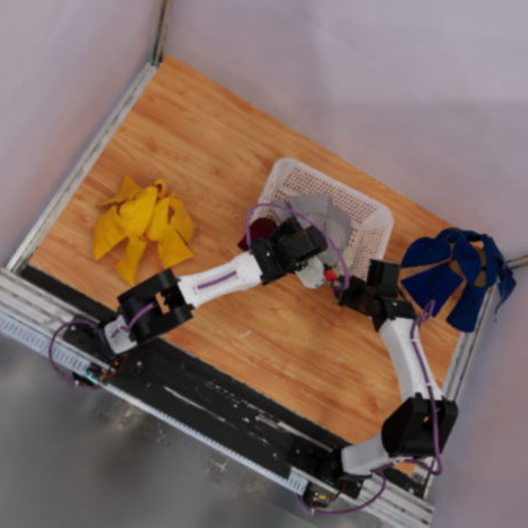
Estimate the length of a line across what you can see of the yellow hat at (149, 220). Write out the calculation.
Actual span: about 24.4 cm
Endpoints: (92, 247), (183, 205)
Apparent span = sqrt((183 - 92)^2 + (247 - 205)^2) = 100 px
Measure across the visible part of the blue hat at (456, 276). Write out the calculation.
Actual span: about 23.6 cm
Endpoints: (418, 305), (496, 246)
Apparent span = sqrt((496 - 418)^2 + (305 - 246)^2) = 98 px
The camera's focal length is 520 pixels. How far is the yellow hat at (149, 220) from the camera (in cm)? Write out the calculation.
Distance from the camera = focal length * actual span / apparent span = 520 * 24.4 / 100 = 126.9 cm
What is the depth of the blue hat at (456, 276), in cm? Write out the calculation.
Distance from the camera = focal length * actual span / apparent span = 520 * 23.6 / 98 = 125.2 cm
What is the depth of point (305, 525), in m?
1.25
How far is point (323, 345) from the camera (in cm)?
137.0
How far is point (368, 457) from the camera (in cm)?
106.4
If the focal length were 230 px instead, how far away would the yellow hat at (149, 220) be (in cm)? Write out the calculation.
Distance from the camera = focal length * actual span / apparent span = 230 * 24.4 / 100 = 56.1 cm
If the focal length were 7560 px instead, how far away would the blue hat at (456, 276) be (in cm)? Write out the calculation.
Distance from the camera = focal length * actual span / apparent span = 7560 * 23.6 / 98 = 1820.6 cm
